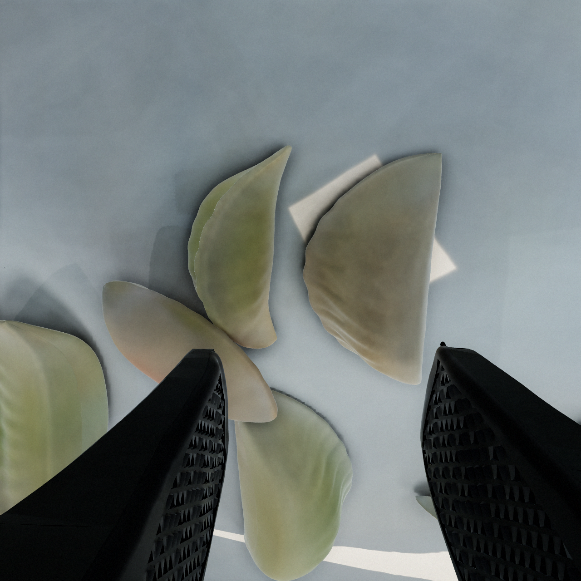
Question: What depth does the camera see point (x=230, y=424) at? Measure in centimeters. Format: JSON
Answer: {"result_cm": 14.5}

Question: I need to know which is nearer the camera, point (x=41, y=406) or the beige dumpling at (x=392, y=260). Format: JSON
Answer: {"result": "beige dumpling at (x=392, y=260)"}

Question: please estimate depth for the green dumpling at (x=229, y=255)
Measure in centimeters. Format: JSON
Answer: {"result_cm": 10.1}

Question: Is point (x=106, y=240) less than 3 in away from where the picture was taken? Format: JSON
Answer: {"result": false}

